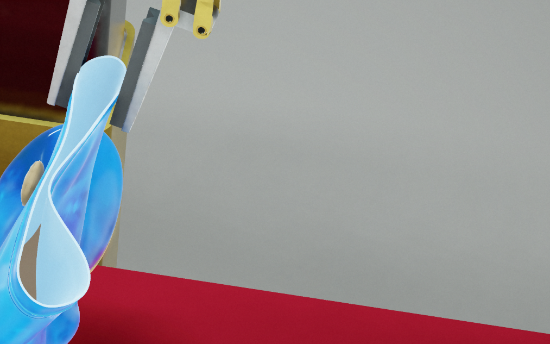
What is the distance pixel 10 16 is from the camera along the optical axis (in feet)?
5.239

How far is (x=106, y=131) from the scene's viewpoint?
166.8cm

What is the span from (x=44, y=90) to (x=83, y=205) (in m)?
0.493

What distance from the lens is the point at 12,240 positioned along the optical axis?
3.432ft

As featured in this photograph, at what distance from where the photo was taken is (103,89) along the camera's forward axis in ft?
3.671

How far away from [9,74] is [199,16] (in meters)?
0.620

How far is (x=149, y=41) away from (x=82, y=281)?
0.137m

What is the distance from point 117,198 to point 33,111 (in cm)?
36.6

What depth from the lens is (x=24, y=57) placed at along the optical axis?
162.5cm

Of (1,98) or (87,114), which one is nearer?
(87,114)

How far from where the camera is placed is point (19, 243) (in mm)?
1026

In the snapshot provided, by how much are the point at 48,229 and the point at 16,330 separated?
0.190 feet

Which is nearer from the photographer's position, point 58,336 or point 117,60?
point 117,60

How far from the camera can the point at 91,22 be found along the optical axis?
1.063 meters

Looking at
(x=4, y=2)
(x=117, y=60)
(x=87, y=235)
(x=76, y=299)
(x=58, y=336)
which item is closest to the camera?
(x=76, y=299)

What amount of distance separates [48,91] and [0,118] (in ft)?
0.166

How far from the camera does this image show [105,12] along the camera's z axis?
1.593 meters

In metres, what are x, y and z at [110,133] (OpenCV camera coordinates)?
(-0.141, -0.033, 1.677)

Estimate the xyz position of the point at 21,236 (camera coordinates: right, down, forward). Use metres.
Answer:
(-0.134, 0.034, 1.029)

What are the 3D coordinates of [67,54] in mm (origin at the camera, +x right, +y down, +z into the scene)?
(-114, -65, 1073)

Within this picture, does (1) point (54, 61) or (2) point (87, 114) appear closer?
(2) point (87, 114)

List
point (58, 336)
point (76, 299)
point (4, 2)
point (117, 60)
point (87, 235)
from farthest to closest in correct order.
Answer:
point (4, 2), point (87, 235), point (58, 336), point (117, 60), point (76, 299)

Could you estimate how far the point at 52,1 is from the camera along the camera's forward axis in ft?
5.191
